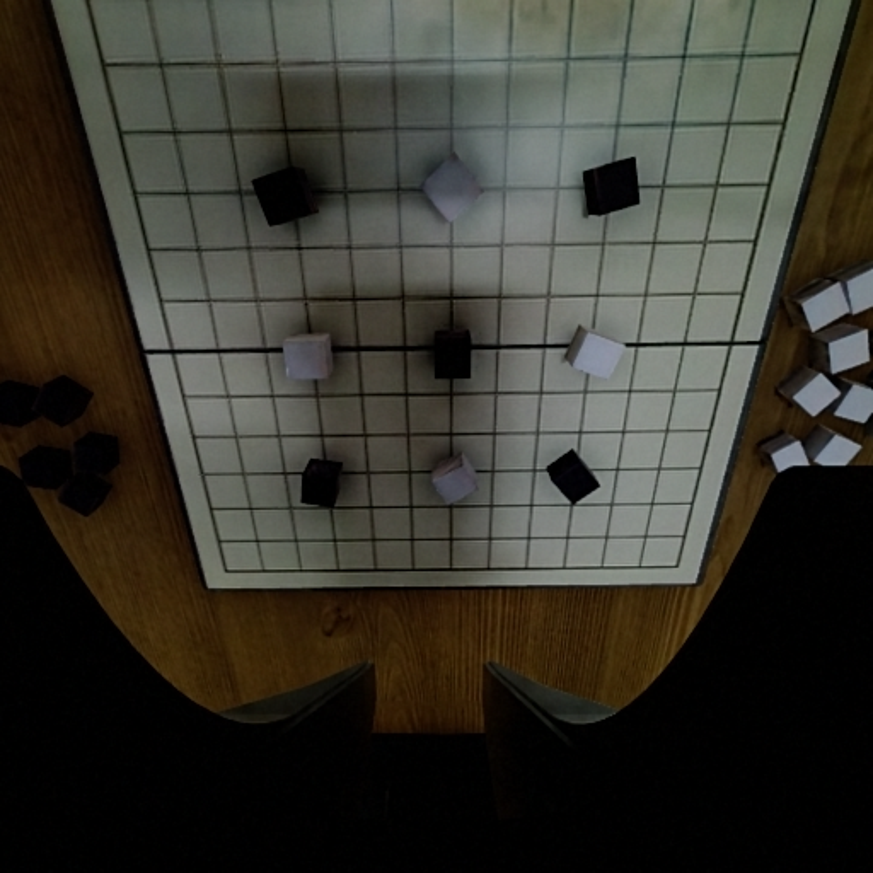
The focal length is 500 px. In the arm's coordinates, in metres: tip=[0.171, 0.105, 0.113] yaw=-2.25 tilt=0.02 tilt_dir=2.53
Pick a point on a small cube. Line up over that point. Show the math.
Small cube: pixel (457, 186)
Where the gripper would land: (431, 525)
Offset right in the picture: about 0.007 m
Offset up in the picture: about 0.107 m
Picture right, in the arm's axes = (cos(yaw), sin(yaw)) = (cos(-2.25), sin(-2.25)) = (-0.628, -0.778)
Picture up, in the arm's axes = (-sin(yaw), cos(yaw)) = (0.778, -0.628)
Move = offset right * picture right + offset up * picture up = 0.007 * (-0.628, -0.778) + 0.107 * (0.778, -0.628) = (0.079, -0.073) m
Goal = tip + move = (0.171, 0.105) + (0.079, -0.073) = (0.250, 0.032) m
Length of the move = sqrt(0.079^2 + (-0.073)^2) = 0.108 m
Already lined up (within 0.02 m)? 0.108 >= 0.02, so no
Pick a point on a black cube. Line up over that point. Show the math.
Black cube: pixel (65, 398)
Where the gripper would land: (431, 525)
Offset right in the picture: about -0.119 m
Offset up in the picture: about 0.047 m
Picture right, in the arm's axes = (cos(yaw), sin(yaw)) = (cos(-2.25), sin(-2.25)) = (-0.628, -0.778)
Picture up, in the arm's axes = (-sin(yaw), cos(yaw)) = (0.778, -0.628)
Move = offset right * picture right + offset up * picture up = -0.119 * (-0.628, -0.778) + 0.047 * (0.778, -0.628) = (0.111, 0.063) m
Goal = tip + move = (0.171, 0.105) + (0.111, 0.063) = (0.282, 0.168) m
Length of the move = sqrt(0.111^2 + 0.063^2) = 0.128 m
Already lined up (within 0.02 m)? 0.128 >= 0.02, so no
